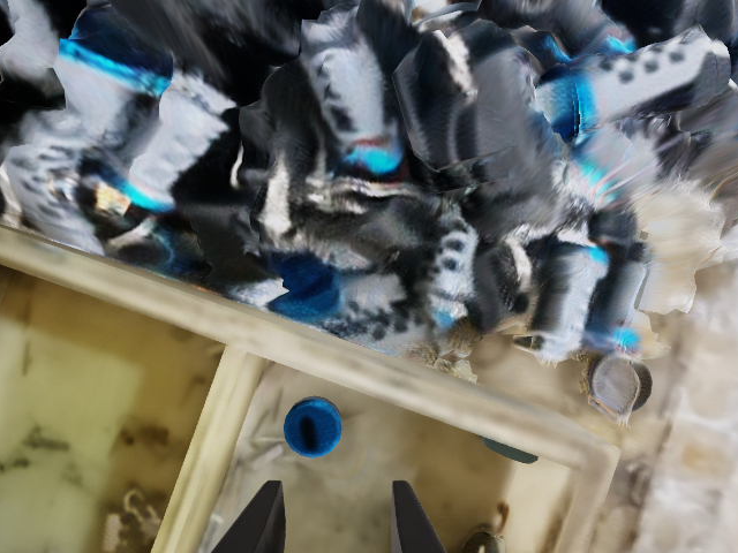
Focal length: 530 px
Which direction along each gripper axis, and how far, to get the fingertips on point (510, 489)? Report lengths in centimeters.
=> 5 cm right / 3 cm down / 3 cm forward
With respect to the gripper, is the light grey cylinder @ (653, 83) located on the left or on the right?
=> right
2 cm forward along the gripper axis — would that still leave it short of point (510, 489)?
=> yes
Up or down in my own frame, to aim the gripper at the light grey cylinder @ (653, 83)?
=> up
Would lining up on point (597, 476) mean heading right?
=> yes
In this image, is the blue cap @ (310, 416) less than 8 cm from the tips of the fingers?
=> yes
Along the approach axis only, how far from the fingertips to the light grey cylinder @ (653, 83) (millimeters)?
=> 25 mm
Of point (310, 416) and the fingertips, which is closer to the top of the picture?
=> point (310, 416)
